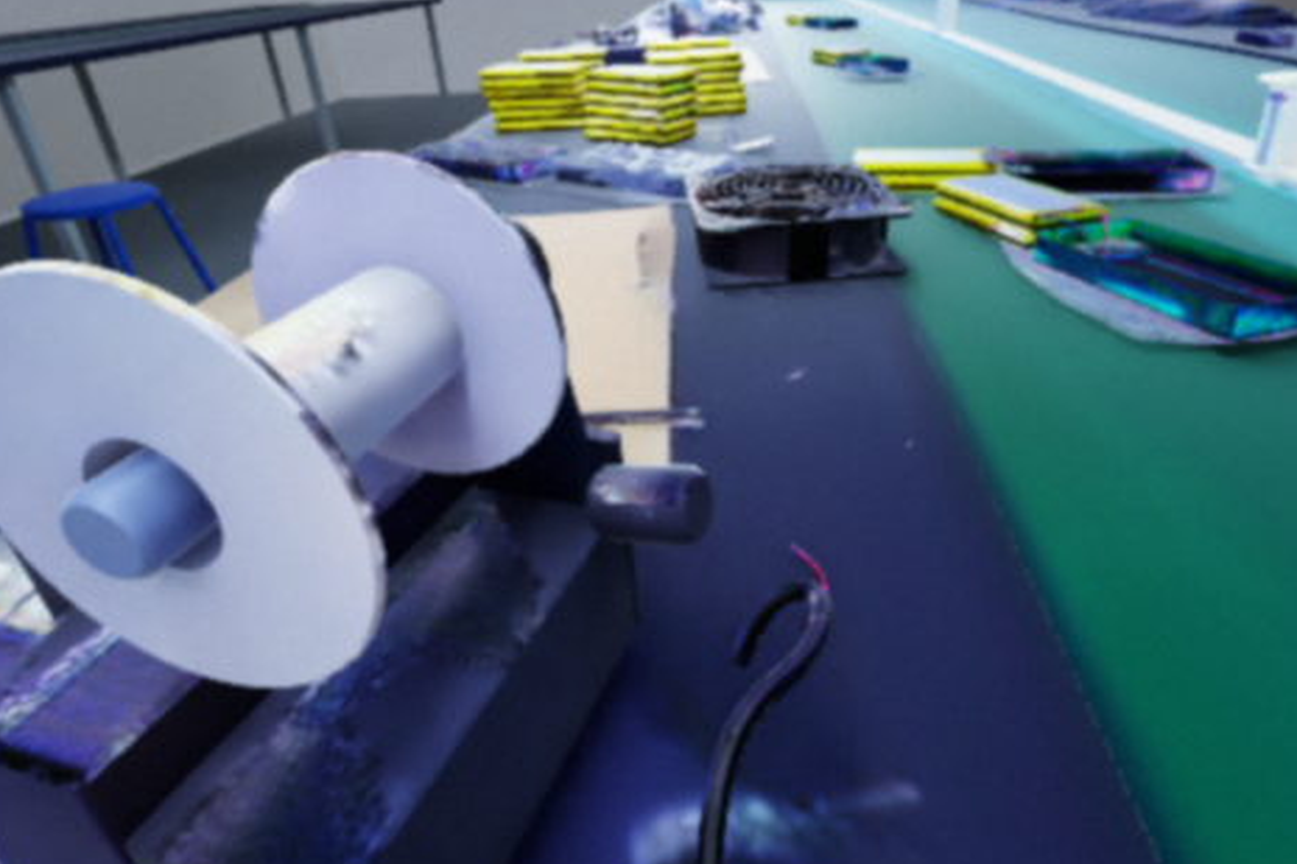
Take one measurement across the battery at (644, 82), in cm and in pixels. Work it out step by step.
Real span ≈ 12.1 cm
Edge pixels: (587, 79), (698, 85)
Span in pixels = √((698 − 587)² + (85 − 79)²) = 111 px
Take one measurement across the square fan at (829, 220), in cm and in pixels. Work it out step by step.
Real span ≈ 12.7 cm
Edge pixels: (693, 231), (911, 214)
Span in pixels = √((911 − 693)² + (231 − 214)²) = 219 px
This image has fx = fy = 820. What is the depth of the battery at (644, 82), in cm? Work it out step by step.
Distance from the camera = focal length × real span ÷ span in pixels = 820 × 12.1 ÷ 111 = 89.4 cm
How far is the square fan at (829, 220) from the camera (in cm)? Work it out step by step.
Distance from the camera = focal length × real span ÷ span in pixels = 820 × 12.7 ÷ 219 = 47.6 cm
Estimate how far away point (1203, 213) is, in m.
0.589
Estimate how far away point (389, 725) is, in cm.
15.6
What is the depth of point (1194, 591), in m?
0.254
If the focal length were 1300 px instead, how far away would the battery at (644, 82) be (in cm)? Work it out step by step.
Distance from the camera = focal length × real span ÷ span in pixels = 1300 × 12.1 ÷ 111 = 141.7 cm
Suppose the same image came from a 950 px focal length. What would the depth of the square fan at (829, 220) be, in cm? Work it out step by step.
Distance from the camera = focal length × real span ÷ span in pixels = 950 × 12.7 ÷ 219 = 55.1 cm
